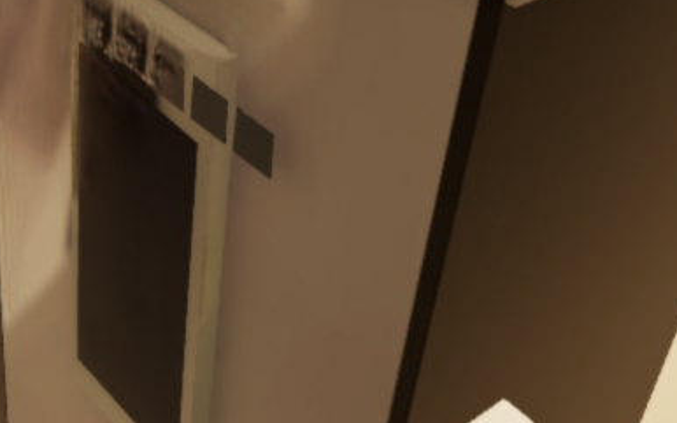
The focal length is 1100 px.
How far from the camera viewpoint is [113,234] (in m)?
0.537

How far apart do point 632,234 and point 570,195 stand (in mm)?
81

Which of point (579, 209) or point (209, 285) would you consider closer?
point (579, 209)

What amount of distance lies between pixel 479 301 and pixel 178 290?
15.5 cm

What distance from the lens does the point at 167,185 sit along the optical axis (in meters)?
0.481

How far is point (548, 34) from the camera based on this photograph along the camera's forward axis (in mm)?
346

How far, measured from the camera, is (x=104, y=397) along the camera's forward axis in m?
0.615

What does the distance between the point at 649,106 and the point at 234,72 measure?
6.45 inches

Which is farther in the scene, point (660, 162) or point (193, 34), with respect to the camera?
point (660, 162)

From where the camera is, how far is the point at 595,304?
505 mm

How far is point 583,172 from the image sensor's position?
42.0 cm

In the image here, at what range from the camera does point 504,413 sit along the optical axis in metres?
0.179

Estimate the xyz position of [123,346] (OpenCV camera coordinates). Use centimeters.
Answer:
(-10.9, 6.8, 57.2)

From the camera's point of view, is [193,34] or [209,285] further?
[209,285]

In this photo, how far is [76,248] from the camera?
57.6 centimetres

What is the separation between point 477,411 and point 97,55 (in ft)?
0.744

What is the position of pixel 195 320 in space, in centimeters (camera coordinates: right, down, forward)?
(-6.4, 4.9, 50.4)
